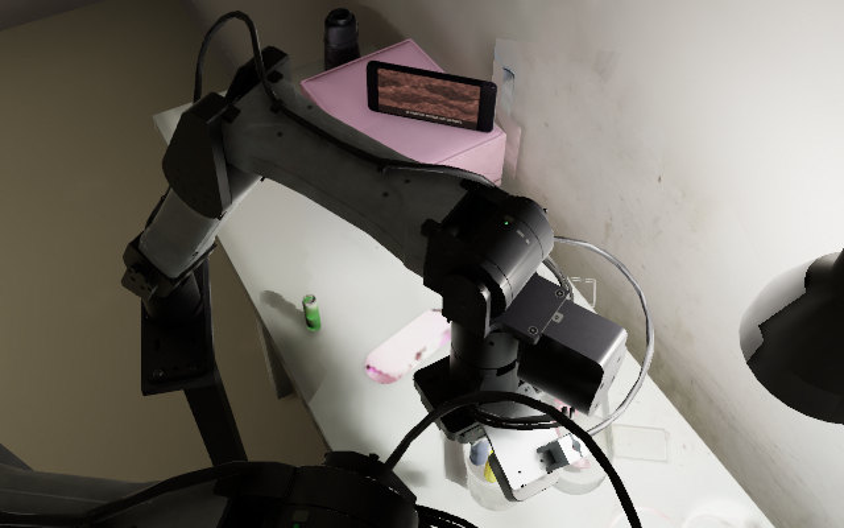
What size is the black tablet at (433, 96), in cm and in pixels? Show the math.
Actual size ≈ 16.3 cm
Endpoints: (366, 84), (495, 108)
Size in pixels = √((495 − 366)² + (108 − 84)²) = 131 px
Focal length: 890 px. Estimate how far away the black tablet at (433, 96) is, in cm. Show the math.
Depth = focal length × actual size / size in pixels = 890 × 16.3 / 131 = 110.7 cm
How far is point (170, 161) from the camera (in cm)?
69.9
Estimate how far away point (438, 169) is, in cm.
60.0
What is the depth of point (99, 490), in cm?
37.4
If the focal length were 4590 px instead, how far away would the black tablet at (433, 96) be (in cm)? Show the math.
Depth = focal length × actual size / size in pixels = 4590 × 16.3 / 131 = 571.1 cm
